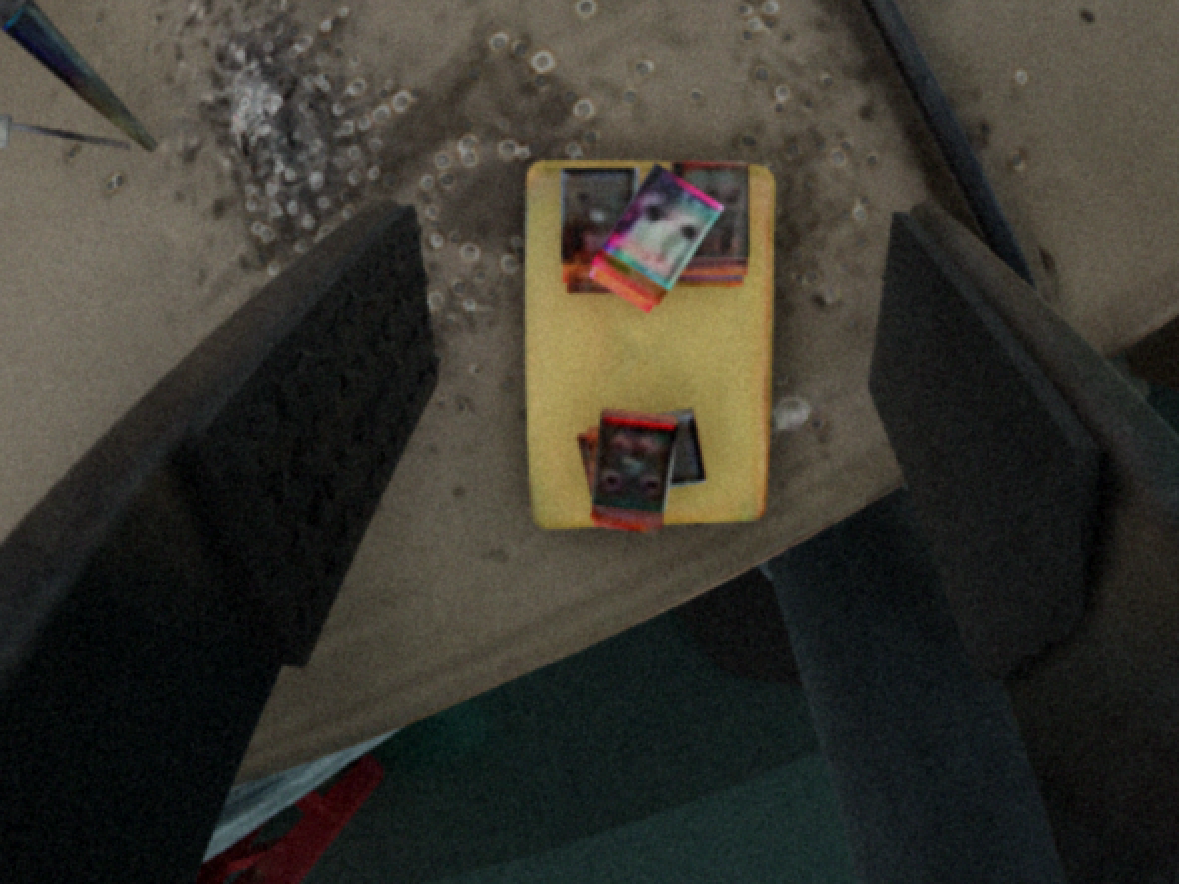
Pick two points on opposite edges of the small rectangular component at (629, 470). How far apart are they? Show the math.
Physical size ≈ 1.2 cm
Endpoints: (594, 466), (672, 475)
Apparent size = √((672 − 594)² + (475 − 466)²) = 79 px
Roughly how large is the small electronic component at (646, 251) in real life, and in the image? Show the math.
Physical size ≈ 1.9 cm
Endpoints: (618, 295), (690, 184)
Apparent size = √((690 − 618)² + (295 − 184)²) = 132 px
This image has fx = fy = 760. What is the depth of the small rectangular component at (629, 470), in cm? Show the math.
Distance = focal length × physical size ÷ apparent size = 760 × 1.2 ÷ 79 = 11.5 cm
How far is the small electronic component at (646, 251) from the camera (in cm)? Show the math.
Distance = focal length × physical size ÷ apparent size = 760 × 1.9 ÷ 132 = 10.9 cm
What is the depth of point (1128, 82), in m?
0.115
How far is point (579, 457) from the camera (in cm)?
12.8
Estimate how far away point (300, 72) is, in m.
0.118
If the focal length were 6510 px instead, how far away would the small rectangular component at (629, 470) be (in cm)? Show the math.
Distance = focal length × physical size ÷ apparent size = 6510 × 1.2 ÷ 79 = 98.9 cm
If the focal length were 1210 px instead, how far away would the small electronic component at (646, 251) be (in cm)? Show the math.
Distance = focal length × physical size ÷ apparent size = 1210 × 1.9 ÷ 132 = 17.4 cm
